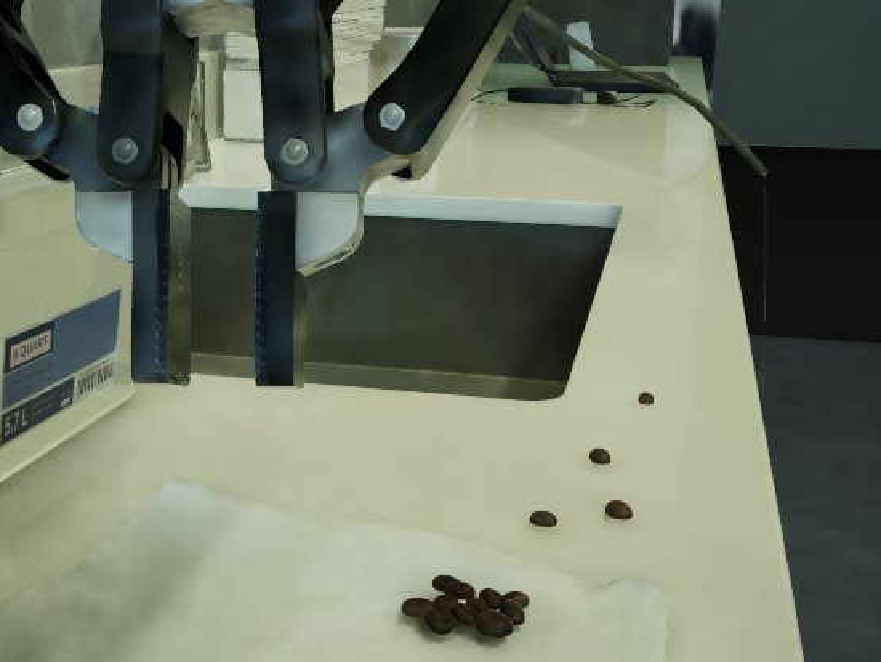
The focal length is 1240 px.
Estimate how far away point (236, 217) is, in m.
1.146
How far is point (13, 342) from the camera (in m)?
0.429
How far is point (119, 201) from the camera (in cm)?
24.0
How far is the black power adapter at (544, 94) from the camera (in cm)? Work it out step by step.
Physical span ≈ 12.0 cm
Endpoints: (508, 93), (582, 96)
Span in pixels = sqrt((582 - 508)^2 + (96 - 93)^2) = 74 px
Depth = focal length * physical span / span in pixels = 1240 * 12.0 / 74 = 201.1 cm
